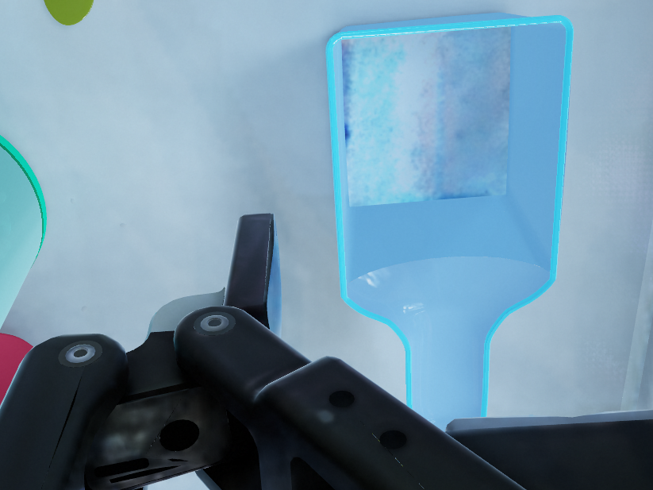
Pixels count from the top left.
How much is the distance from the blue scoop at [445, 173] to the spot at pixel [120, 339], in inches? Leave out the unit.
4.9
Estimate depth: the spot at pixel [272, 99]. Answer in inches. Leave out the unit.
9.6
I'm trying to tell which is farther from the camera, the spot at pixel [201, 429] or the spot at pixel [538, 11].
spot at pixel [538, 11]
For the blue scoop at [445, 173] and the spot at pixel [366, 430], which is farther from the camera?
blue scoop at [445, 173]
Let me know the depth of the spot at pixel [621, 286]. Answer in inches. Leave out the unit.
11.0
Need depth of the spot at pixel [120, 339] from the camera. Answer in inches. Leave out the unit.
11.3
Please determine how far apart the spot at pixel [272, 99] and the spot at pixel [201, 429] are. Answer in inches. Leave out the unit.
5.7
